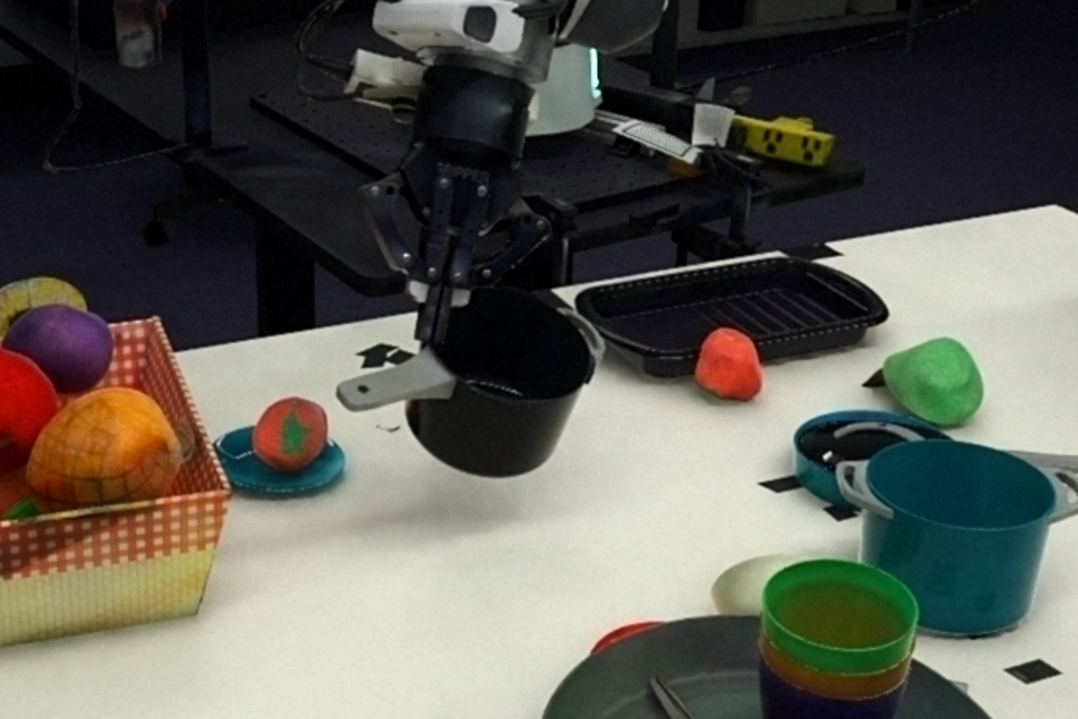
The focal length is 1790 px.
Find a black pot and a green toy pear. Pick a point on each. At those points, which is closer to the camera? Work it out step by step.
Black pot: at (523, 413), depth ≈ 113.5 cm
Green toy pear: at (936, 372), depth ≈ 132.3 cm
Compare the depths: 113.5 < 132.3
Closer: black pot
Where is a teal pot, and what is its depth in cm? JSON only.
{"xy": [928, 492], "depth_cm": 117.3}
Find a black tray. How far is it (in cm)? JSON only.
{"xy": [640, 319], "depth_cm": 153.1}
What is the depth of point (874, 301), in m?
1.492
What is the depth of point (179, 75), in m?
2.113
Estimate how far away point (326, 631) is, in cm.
111.1
